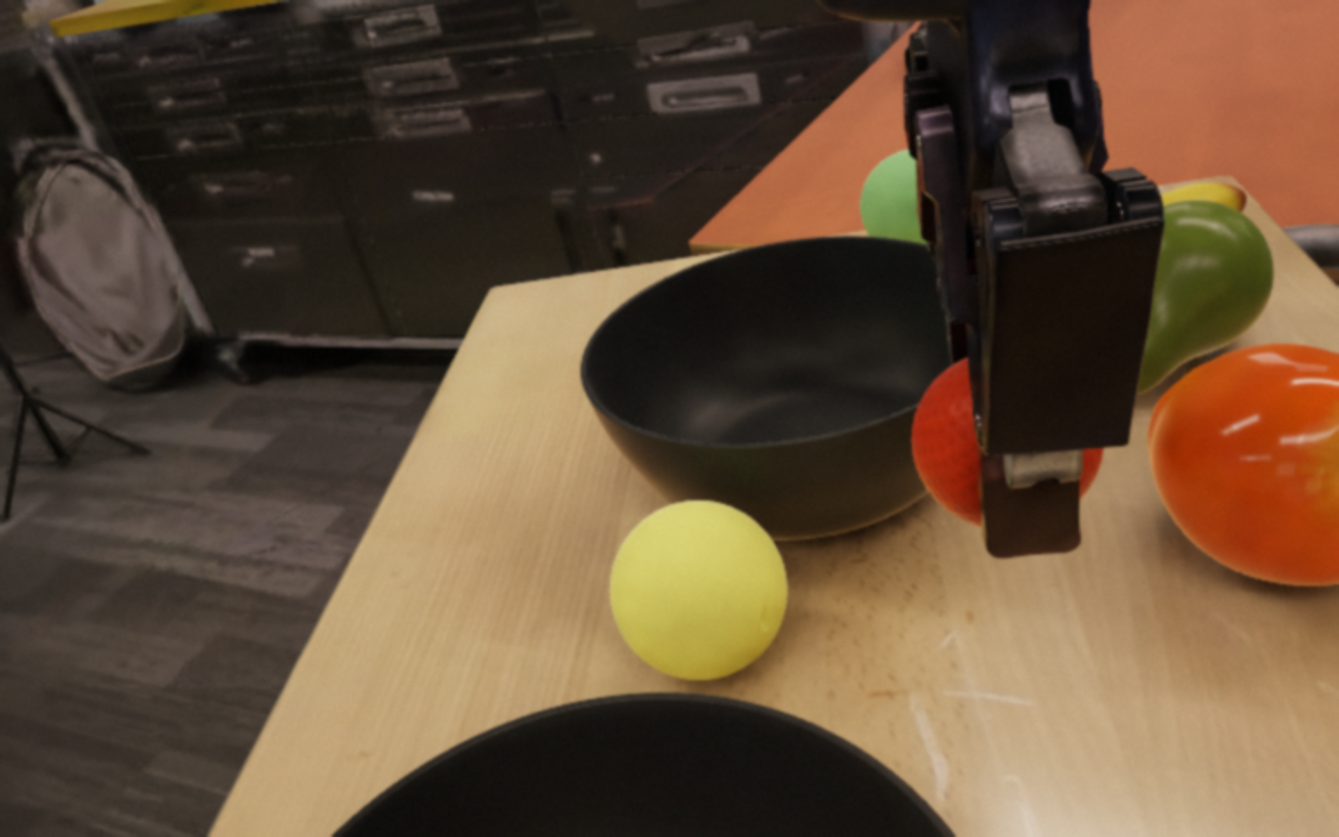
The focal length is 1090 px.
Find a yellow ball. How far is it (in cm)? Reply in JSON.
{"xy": [680, 604], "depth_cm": 34.1}
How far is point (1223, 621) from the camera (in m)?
0.350
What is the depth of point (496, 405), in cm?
57.3
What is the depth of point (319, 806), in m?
0.363
